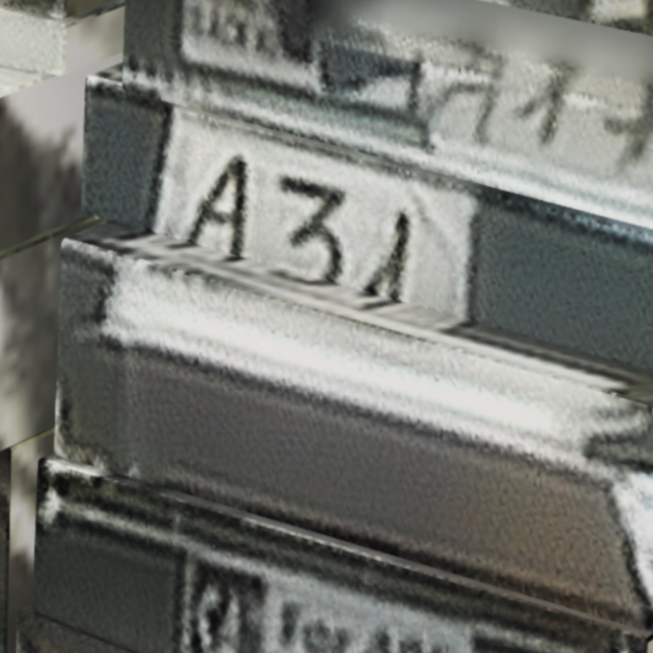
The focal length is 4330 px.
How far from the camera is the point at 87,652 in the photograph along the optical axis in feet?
1.778

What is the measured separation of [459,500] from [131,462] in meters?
0.048

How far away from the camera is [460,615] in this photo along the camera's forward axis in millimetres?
508

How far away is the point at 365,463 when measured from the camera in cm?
51.4

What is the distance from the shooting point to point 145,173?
1.752ft

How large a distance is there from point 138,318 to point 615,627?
74mm

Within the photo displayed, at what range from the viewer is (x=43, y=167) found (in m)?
0.547

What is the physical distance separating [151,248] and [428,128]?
44mm

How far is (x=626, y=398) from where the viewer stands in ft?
1.610

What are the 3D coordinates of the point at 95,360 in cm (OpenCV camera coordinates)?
(-2.9, 0.4, 53.4)

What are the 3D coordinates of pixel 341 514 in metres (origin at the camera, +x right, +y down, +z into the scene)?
(0.002, 0.022, 0.517)

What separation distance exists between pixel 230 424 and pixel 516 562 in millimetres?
42

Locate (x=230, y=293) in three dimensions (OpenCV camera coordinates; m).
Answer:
(-0.012, -0.004, 0.520)

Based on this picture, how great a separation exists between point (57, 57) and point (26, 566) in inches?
2.68

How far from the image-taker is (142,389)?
531 mm

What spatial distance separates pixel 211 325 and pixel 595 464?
0.180ft

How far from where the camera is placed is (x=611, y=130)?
491 mm

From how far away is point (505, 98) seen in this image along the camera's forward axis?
49.8cm
